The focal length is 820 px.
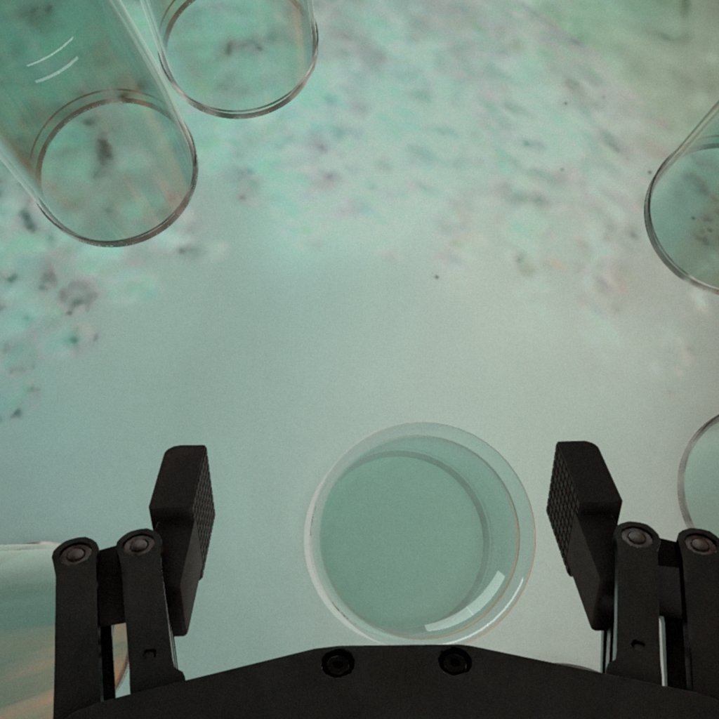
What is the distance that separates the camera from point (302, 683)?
0.110m

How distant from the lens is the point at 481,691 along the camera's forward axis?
10.9 cm

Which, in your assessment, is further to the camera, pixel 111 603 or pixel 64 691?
pixel 111 603

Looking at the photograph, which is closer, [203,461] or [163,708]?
[163,708]

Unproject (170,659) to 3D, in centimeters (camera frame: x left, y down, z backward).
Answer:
(2.7, 4.3, -11.8)

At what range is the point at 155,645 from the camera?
12.0cm

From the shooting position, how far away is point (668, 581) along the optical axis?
0.454 feet

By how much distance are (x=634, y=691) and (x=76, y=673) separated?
0.252ft

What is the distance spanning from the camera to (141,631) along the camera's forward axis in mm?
122

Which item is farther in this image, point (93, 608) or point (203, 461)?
point (203, 461)

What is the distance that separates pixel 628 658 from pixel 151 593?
72mm

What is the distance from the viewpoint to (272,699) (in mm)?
108

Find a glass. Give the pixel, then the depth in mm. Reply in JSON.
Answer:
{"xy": [447, 567], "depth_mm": 184}

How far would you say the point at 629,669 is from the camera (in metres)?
0.116

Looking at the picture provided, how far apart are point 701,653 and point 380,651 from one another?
0.047 meters

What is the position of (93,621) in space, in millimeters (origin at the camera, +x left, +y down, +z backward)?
(40, 39, -124)

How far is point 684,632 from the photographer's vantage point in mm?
124
